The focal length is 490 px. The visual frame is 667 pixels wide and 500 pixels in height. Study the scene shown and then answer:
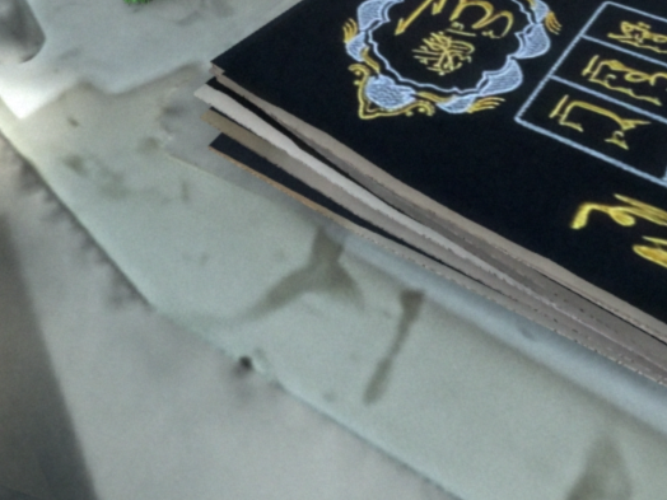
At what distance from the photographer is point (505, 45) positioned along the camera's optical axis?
1.037 ft

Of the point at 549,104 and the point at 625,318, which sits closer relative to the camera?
the point at 625,318

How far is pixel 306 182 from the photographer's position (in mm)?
268

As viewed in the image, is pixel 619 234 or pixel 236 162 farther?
pixel 236 162

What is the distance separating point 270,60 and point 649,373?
0.822 feet

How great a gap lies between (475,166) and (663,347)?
11.7 centimetres

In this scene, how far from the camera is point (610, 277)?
225 mm

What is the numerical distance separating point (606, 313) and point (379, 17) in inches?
8.76

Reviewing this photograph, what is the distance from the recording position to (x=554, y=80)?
29.9 cm

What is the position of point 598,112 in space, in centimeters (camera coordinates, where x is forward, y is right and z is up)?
(28.3, 14.9, 7.7)

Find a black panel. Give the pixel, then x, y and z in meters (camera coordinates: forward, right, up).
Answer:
(236, 57), at (0.294, -0.059, 0.116)

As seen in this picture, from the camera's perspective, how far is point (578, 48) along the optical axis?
0.315 m

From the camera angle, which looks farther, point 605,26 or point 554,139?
point 605,26

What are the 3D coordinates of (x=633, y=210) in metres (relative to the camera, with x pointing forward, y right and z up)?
(0.246, 0.145, 0.019)

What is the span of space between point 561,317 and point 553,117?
4.67 inches

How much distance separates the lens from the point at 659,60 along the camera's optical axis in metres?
0.308

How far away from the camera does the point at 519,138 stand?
27.3cm

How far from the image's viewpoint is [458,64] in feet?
0.997
